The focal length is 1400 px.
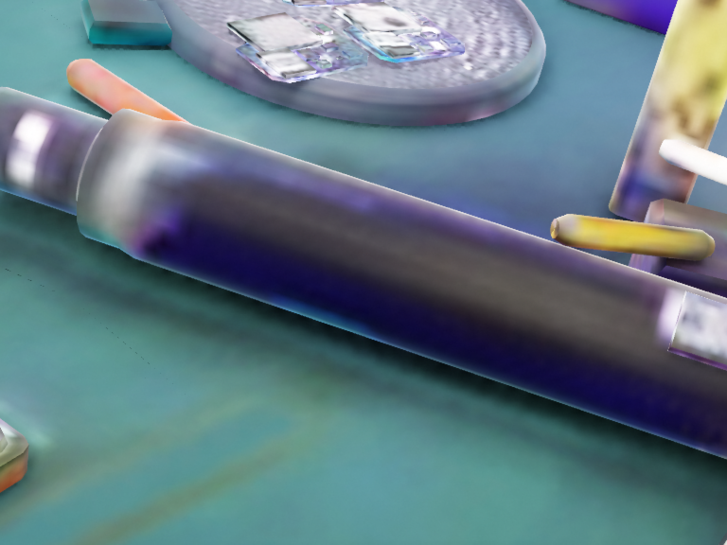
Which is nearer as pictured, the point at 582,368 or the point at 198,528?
the point at 198,528

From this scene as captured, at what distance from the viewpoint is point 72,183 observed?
0.30 meters

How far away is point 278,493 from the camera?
0.26 metres

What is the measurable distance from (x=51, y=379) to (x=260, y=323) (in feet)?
0.16

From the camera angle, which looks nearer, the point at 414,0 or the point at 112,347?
the point at 112,347

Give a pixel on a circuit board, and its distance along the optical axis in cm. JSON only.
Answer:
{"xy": [398, 32], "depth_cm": 40.3}

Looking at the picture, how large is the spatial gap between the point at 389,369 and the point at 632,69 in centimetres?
18.9

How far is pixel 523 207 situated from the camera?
0.36 meters

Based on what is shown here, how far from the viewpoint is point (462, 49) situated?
406mm

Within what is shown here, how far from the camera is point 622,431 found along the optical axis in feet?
0.96

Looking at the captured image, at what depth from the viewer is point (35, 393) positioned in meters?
0.27

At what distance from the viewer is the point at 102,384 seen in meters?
0.28

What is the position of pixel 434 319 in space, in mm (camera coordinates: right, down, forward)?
(14, 9, 283)

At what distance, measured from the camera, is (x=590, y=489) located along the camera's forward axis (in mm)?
277

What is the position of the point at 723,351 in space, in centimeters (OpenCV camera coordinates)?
(7.0, 1.5, 27.2)

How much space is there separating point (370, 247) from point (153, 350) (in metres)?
0.05

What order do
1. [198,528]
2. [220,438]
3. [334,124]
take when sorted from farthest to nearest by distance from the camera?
[334,124] > [220,438] > [198,528]

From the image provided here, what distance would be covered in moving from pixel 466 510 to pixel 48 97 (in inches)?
6.51

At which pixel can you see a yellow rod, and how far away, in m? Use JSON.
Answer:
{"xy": [647, 244], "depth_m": 0.295}
